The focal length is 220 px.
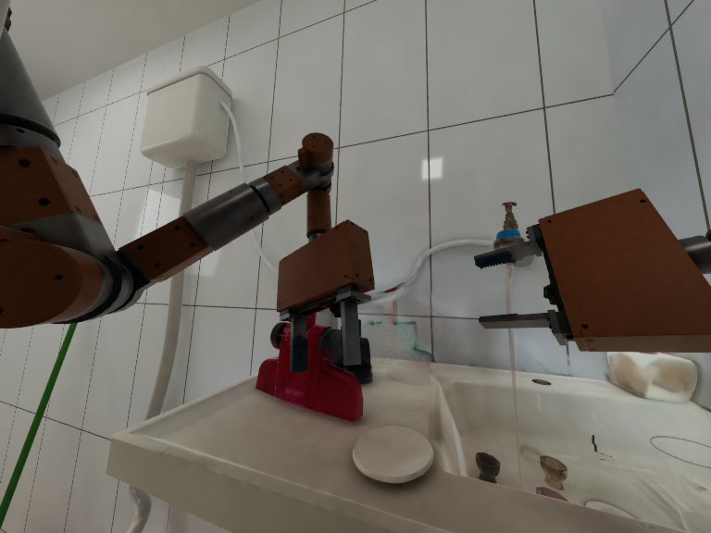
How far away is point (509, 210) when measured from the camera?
1.362 ft

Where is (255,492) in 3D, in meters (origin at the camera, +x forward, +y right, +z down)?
(0.210, -0.093, 0.211)

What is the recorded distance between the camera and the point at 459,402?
0.503 meters

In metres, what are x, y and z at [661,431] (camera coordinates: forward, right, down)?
(0.399, 0.544, 0.294)

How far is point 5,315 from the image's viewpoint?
0.500 feet

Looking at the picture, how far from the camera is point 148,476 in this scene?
0.254 m

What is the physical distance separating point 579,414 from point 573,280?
0.402 m

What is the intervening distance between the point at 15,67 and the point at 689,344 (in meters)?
0.621

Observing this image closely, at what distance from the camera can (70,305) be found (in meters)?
0.168

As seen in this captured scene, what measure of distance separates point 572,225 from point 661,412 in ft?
1.511

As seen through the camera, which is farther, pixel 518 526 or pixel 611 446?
pixel 611 446

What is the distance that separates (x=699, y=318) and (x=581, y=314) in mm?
63

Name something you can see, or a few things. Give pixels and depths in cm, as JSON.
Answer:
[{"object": "cream soap bottle", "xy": [657, 369], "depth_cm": 41.7}, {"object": "small dark cup", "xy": [488, 473], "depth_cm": 35.0}, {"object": "small brown glass", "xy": [557, 471], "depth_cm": 35.3}, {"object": "long pipe", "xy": [168, 356], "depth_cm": 86.0}, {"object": "long thin green rod", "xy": [60, 360], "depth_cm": 101.9}, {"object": "white hose", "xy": [430, 251], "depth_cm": 63.3}]

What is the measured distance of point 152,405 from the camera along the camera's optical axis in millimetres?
847

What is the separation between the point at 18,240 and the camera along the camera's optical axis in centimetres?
15.9

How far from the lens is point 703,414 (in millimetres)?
394

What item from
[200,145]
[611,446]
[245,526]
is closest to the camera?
[245,526]
